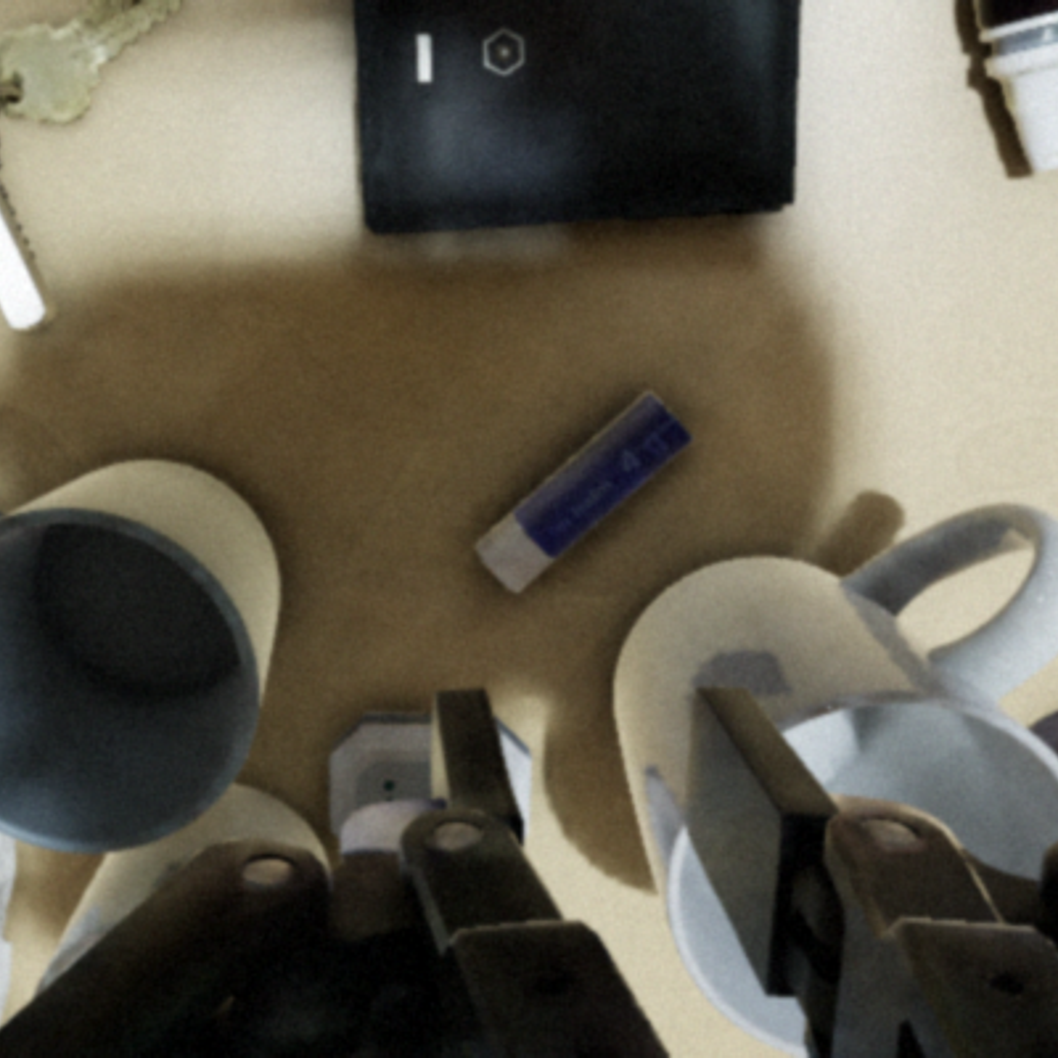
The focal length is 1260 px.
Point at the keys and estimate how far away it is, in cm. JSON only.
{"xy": [54, 56], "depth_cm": 34.7}
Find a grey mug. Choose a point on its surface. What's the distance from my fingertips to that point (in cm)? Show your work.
Where the fingertips would meet: pixel (583, 755), depth ≈ 16.9 cm
Grey mug: pixel (48, 657), depth ≈ 38.1 cm
Ahead = object depth - fingertip depth = 38.1 - 16.9 = 21.2 cm
Right of the fingertips ≈ -12.2 cm
Down from the fingertips ≈ 0.8 cm
Straight-line distance = √(ahead² + right² + down²) = √(21.2² + (-12.2)² + 0.8²) = 24.5 cm
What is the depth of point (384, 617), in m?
0.387
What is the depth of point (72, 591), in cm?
38.6
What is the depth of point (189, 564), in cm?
29.4
